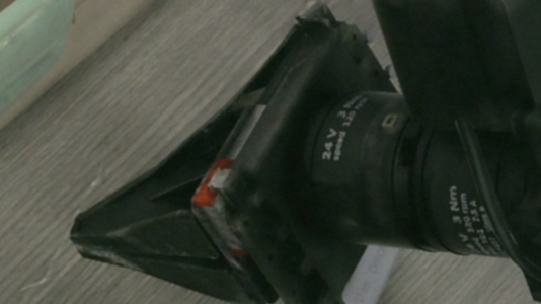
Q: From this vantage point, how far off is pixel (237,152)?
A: 1.142 metres.
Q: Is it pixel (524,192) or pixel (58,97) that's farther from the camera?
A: Pixel (58,97).
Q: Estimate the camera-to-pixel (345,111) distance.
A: 1.137 metres.
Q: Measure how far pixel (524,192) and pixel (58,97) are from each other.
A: 0.375 metres.
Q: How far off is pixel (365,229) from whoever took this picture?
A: 1.133 metres.
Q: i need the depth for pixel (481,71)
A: 1.061 metres.
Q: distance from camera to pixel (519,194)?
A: 1.079 metres.
